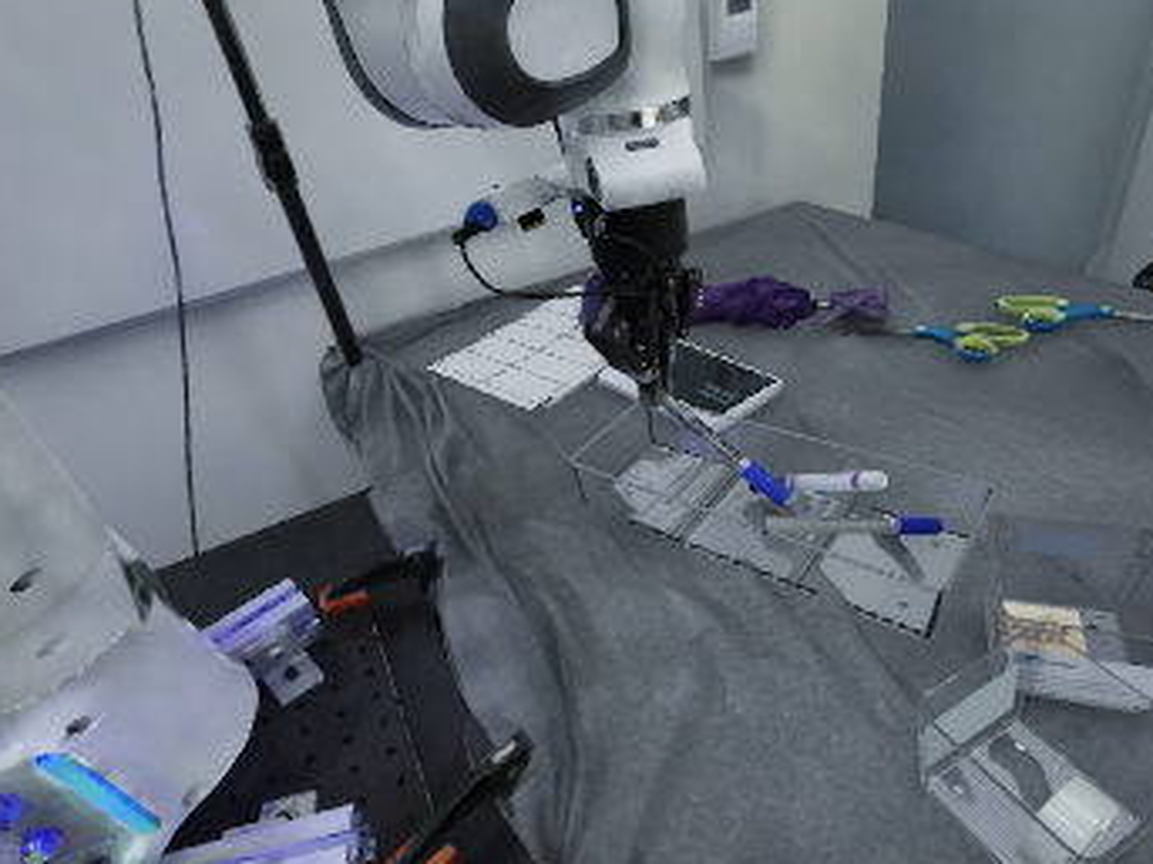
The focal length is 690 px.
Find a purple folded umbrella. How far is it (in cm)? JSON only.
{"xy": [768, 290], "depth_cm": 89.3}
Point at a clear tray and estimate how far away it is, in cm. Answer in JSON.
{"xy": [1043, 687], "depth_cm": 40.7}
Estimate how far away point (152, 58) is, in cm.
81.9
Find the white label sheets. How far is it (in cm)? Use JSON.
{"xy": [519, 347], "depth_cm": 97.0}
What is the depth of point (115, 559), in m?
0.355
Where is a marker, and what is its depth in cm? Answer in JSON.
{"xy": [831, 526], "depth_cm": 52.9}
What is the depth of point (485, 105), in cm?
36.6
